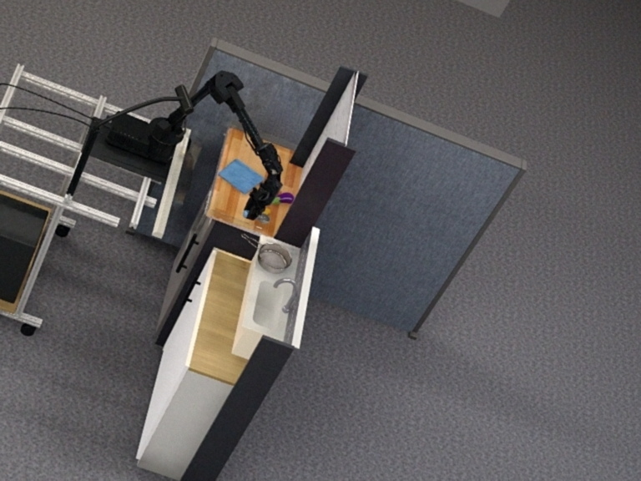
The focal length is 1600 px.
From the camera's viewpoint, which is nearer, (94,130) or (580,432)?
(94,130)

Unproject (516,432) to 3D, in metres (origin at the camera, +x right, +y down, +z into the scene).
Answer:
(0.652, 0.638, 5.328)

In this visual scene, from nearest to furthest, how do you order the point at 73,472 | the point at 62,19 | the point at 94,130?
the point at 94,130 < the point at 73,472 < the point at 62,19

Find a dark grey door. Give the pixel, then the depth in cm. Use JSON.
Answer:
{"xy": [174, 281], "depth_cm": 496.0}

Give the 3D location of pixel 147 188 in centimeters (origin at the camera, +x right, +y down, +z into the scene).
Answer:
(-49.2, -14.8, 454.8)

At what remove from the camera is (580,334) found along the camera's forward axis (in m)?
5.780

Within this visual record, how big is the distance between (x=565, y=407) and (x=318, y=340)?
91.3 centimetres

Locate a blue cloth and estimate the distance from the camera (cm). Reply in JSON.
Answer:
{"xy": [235, 173], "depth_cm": 472.8}

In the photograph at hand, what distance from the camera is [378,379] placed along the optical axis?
5.248m

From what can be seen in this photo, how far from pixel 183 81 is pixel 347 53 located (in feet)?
2.649

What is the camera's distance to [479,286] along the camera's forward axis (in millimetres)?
5746

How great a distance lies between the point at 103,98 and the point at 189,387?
0.938 m

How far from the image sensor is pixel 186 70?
5922mm

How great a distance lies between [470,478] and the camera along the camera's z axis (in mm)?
5114

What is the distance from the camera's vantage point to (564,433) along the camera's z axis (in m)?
5.410

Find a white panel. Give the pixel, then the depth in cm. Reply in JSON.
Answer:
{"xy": [174, 375], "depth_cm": 445.8}

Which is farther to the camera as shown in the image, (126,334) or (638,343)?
(638,343)

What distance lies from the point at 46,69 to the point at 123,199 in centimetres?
62.2

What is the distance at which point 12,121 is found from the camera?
14.925 ft

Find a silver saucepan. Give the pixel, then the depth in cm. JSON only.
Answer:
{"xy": [280, 259], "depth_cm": 456.5}

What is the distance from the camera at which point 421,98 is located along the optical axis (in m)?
6.364
